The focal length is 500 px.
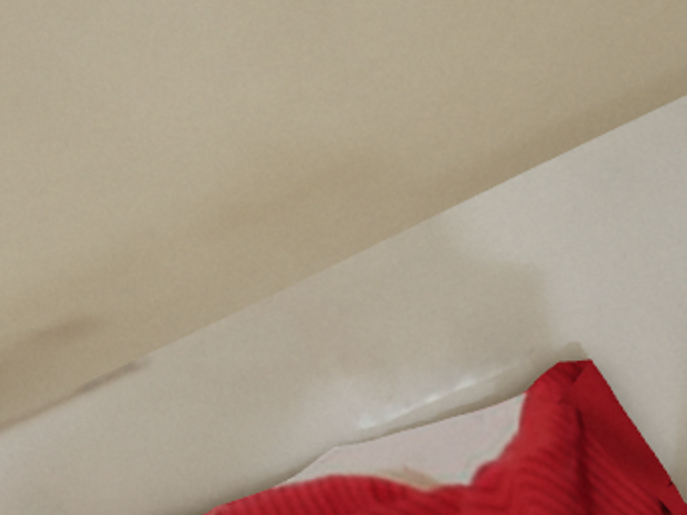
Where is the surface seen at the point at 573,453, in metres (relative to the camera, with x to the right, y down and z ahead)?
(0.093, 0.078, 0.171)

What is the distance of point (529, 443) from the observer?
178mm

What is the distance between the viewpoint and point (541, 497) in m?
0.163

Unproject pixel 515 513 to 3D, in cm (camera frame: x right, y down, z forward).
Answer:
(6.4, 9.3, 15.9)

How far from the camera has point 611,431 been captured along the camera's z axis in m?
0.173

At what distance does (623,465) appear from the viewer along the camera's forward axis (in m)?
0.164

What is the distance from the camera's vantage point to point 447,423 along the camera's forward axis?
195mm

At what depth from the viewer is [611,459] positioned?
0.549 feet

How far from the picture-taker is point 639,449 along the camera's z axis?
165 mm

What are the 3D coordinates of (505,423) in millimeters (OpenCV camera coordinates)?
(70, 69, 187)

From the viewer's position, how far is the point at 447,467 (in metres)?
0.183

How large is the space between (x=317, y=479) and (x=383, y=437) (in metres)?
0.030

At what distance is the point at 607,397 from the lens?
180 mm
